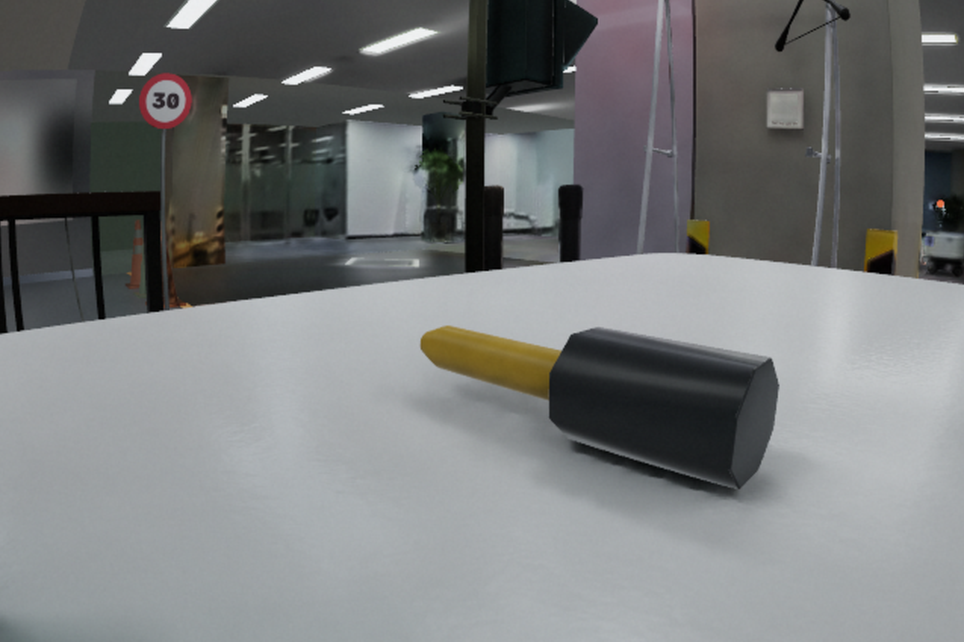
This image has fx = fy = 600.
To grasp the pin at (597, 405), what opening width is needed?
1.7 centimetres
